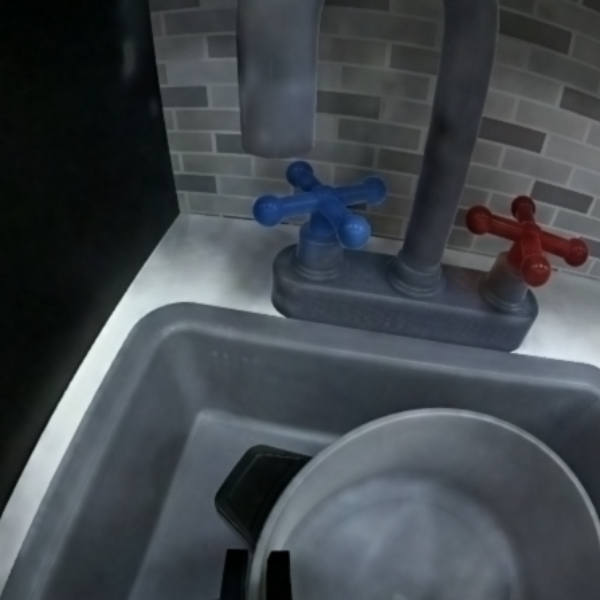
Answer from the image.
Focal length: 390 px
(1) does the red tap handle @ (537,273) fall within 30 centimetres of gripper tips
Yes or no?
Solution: Yes.
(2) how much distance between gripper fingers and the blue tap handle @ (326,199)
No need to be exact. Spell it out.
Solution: Fourteen centimetres.
